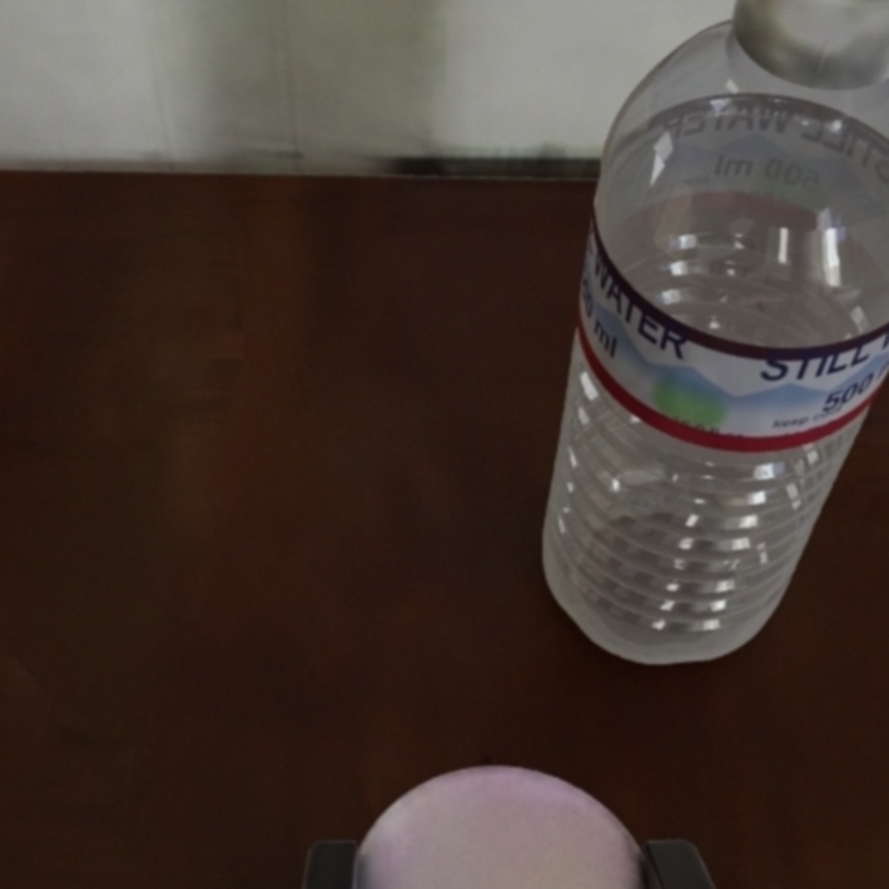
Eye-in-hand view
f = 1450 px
The water bottle at pixel column 738, row 225 is approximately 6.1 cm in width.
The camera is separated from the water bottle at pixel column 738, row 225 by 24.4 cm.
